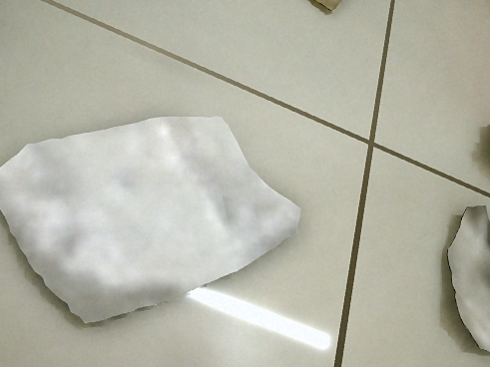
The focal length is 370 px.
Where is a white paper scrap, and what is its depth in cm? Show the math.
Location: (133, 207)
Edges: (24, 254), (245, 158)
Apparent span = √((245 - 24)² + (254 - 158)²) = 241 px
True span ≈ 9.2 cm
Distance = focal length × true span / apparent span = 370 × 9.2 / 241 = 14.1 cm
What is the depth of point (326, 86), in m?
0.199
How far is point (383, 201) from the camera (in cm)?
17.5
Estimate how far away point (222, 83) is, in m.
0.181
